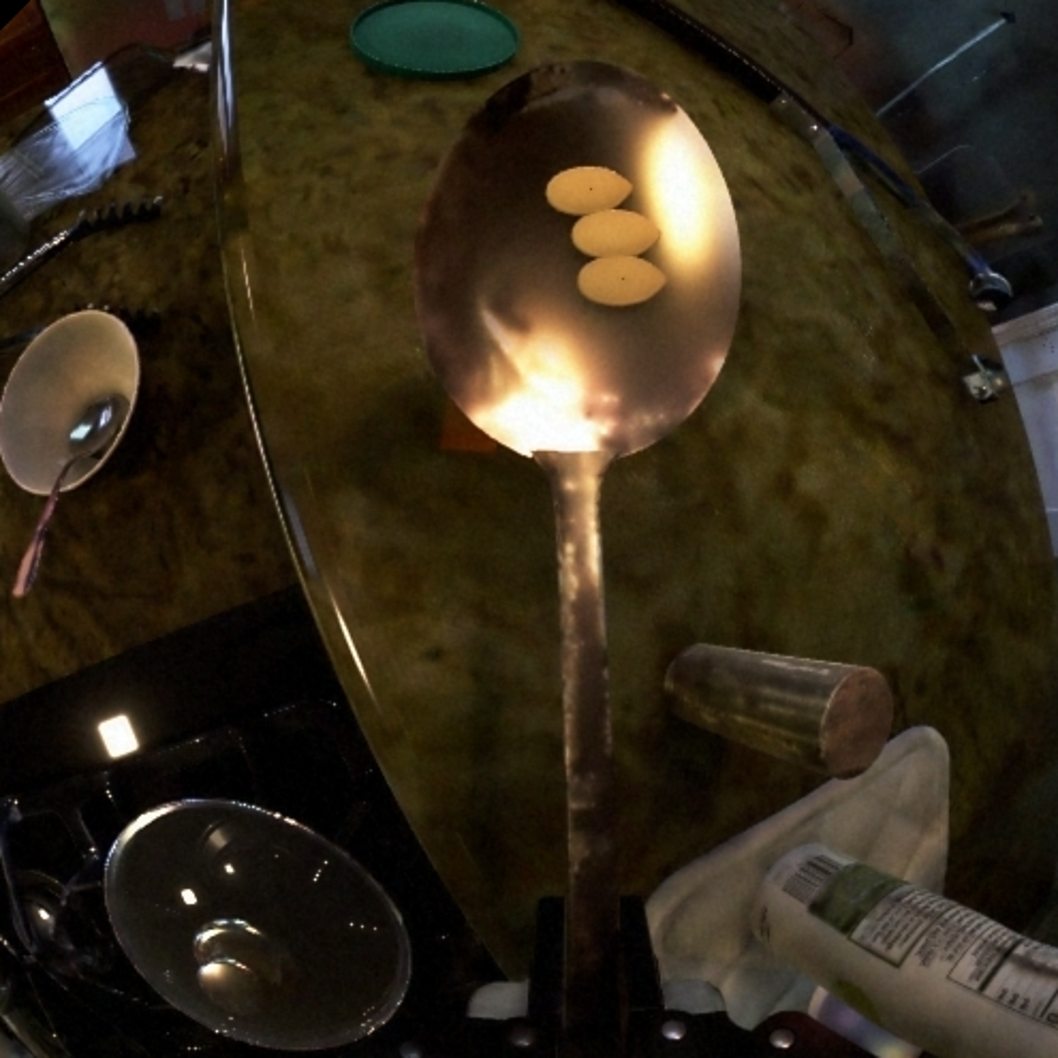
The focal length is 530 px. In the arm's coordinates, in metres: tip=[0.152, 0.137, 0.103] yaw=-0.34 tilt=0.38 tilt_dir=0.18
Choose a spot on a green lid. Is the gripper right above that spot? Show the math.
Green lid: pixel (484, 48)
Spot straight below the gripper: (531, 828)
Gap right in the picture ≈ -0.032 m
Gap up in the picture ≈ 0.344 m
Picture right, in the arm's axes = (cos(yaw), sin(yaw)) = (cos(-0.34), sin(-0.34)) = (0.943, -0.333)
Picture up, in the arm's axes = (-sin(yaw), cos(yaw)) = (0.333, 0.943)
Move = gap right · picture right + gap up · picture up = -0.032 · (0.943, -0.333) + 0.344 · (0.333, 0.943) = (0.084, 0.335) m
Goal = tip + move = (0.152, 0.137) + (0.084, 0.335) = (0.236, 0.472) m
Length of the move = √(0.084² + 0.335²) = 0.345 m
Lined up (within 0.02 m)? 0.345 ≥ 0.02, so no
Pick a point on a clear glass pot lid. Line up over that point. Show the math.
Clear glass pot lid: pixel (278, 945)
Spot straight below the gripper: (531, 828)
Gap right in the picture ≈ -0.120 m
Gap up in the picture ≈ -0.109 m
Picture right, in the arm's axes = (cos(yaw), sin(yaw)) = (cos(-0.34), sin(-0.34)) = (0.943, -0.333)
Picture up, in the arm's axes = (-sin(yaw), cos(yaw)) = (0.333, 0.943)
Move = gap right · picture right + gap up · picture up = -0.120 · (0.943, -0.333) + (-0.109) · (0.333, 0.943) = (-0.149, -0.063) m
Goal = tip + move = (0.152, 0.137) + (-0.149, -0.063) = (0.003, 0.074) m
Length of the move = √((-0.149)² + (-0.063)²) = 0.162 m
Lined up before moving (within 0.02 m)? 0.162 ≥ 0.02, so no
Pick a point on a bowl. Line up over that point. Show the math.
Bowl: pixel (39, 419)
Spot straight below the gripper: (531, 828)
Gap right in the picture ≈ -0.303 m
Gap up in the picture ≈ 0.182 m
Picture right, in the arm's axes = (cos(yaw), sin(yaw)) = (cos(-0.34), sin(-0.34)) = (0.943, -0.333)
Picture up, in the arm's axes = (-sin(yaw), cos(yaw)) = (0.333, 0.943)
Move = gap right · picture right + gap up · picture up = -0.303 · (0.943, -0.333) + 0.182 · (0.333, 0.943) = (-0.225, 0.273) m
Goal = tip + move = (0.152, 0.137) + (-0.225, 0.273) = (-0.073, 0.410) m
Length of the move = √((-0.225)² + 0.273²) = 0.354 m
Lined up before moving (within 0.02 m)? 0.354 ≥ 0.02, so no
